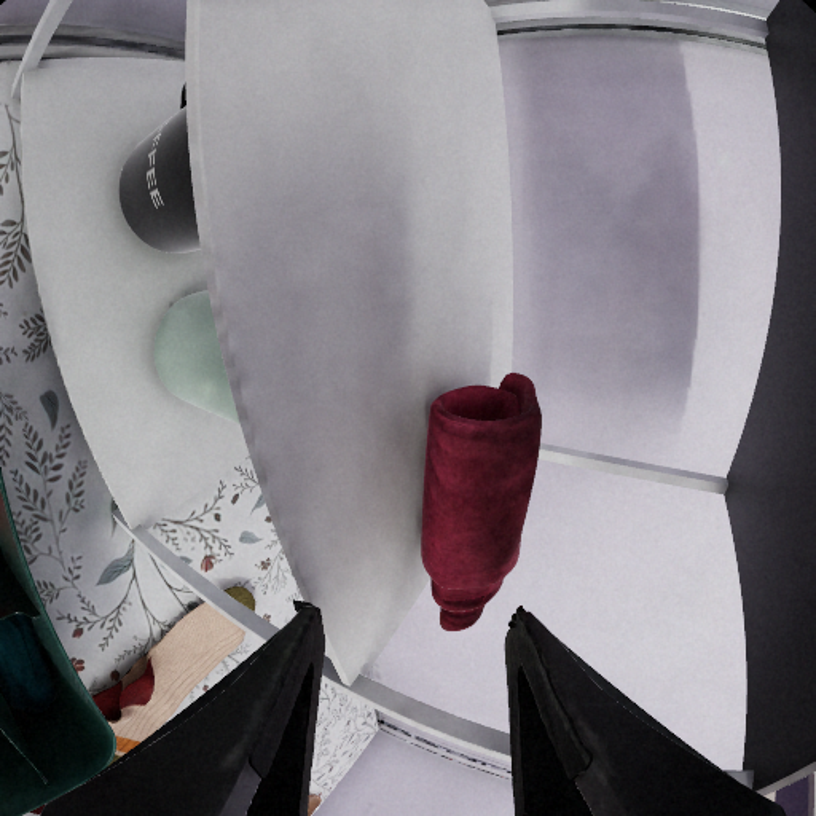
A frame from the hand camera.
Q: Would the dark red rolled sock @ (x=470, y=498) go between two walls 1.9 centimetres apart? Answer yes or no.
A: No.
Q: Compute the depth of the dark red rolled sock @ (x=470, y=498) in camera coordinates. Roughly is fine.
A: Looks like 0.12 metres.
